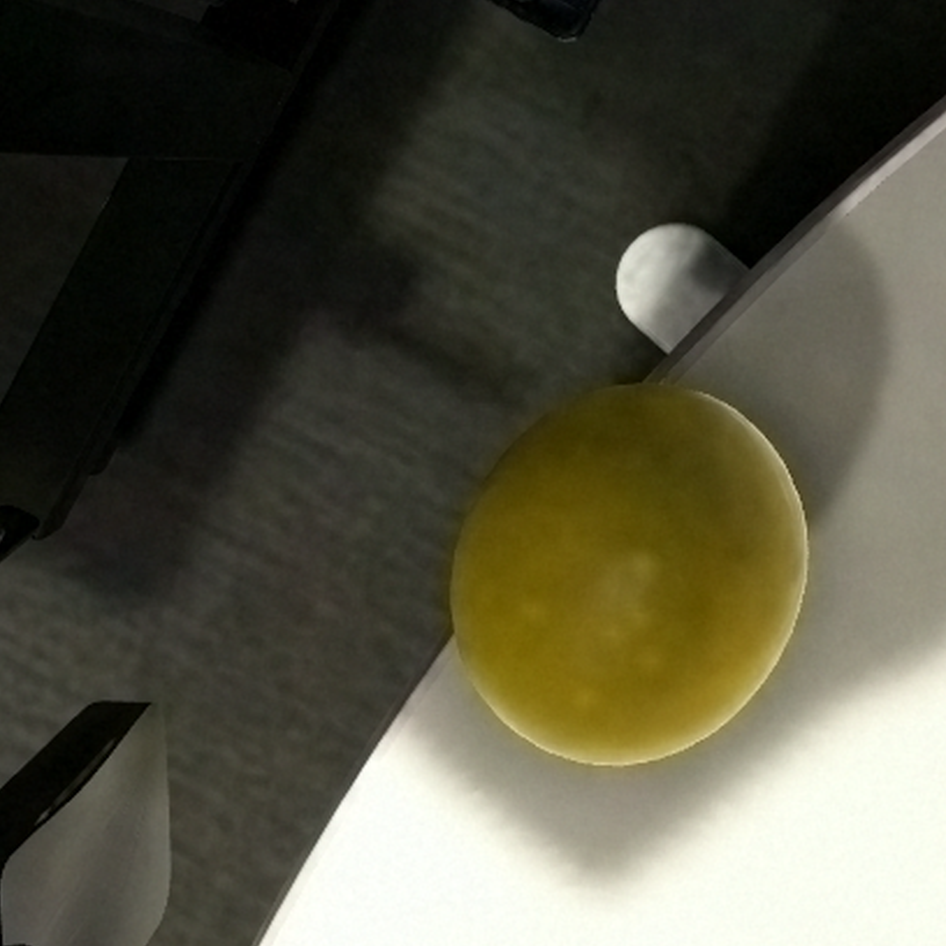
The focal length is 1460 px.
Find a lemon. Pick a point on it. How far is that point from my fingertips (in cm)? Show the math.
Where the fingertips would meet: pixel (598, 743), depth: about 15.9 cm
Lemon: pixel (699, 543), depth: about 20.7 cm
Ahead = object depth - fingertip depth = 20.7 - 15.9 = 4.8 cm
Right of the fingertips: about 1.3 cm
Down from the fingertips: about -1.3 cm
Total distance = sqrt(ahead^2 + right^2 + down^2) = sqrt(4.8^2 + 1.3^2 + (-1.3)^2) = 5.1 cm
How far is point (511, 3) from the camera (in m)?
0.299
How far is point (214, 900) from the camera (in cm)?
103.0
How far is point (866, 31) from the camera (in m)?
0.986
